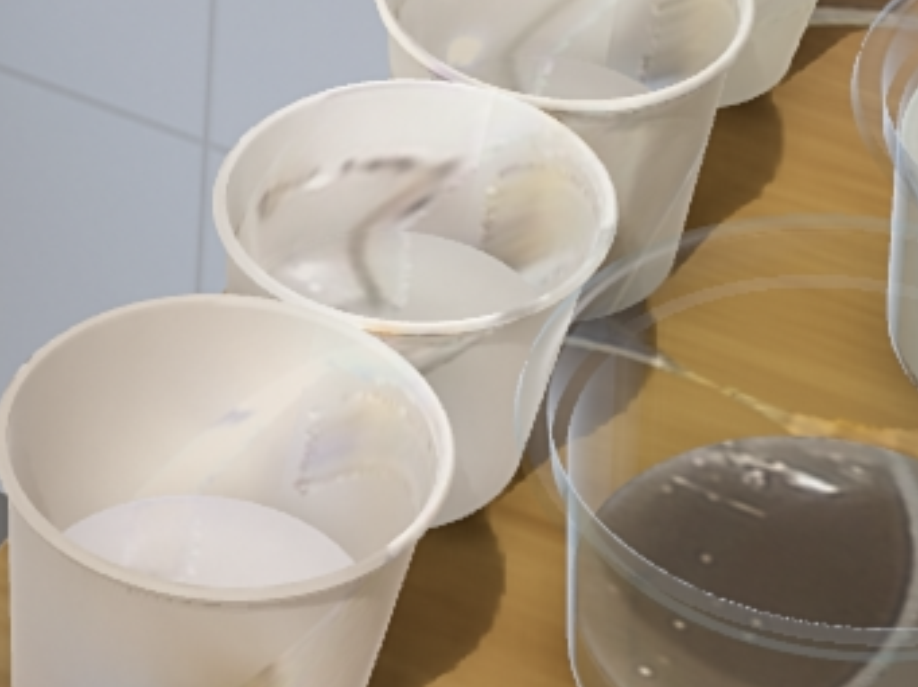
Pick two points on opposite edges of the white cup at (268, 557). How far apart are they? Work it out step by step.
Physical size ~ 6.0 cm
Edge pixels: (11, 577), (414, 547)
Apparent size = sqrt((414 - 11)**2 + (577 - 547)**2) = 404 px
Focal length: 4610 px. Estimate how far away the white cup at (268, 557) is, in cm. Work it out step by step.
Depth = focal length * physical size / apparent size = 4610 * 6.0 / 404 = 68.5 cm
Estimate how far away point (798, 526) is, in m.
0.734
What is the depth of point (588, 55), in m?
0.809
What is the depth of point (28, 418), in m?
0.683
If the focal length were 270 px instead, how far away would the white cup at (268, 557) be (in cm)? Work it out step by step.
Depth = focal length * physical size / apparent size = 270 * 6.0 / 404 = 4.0 cm
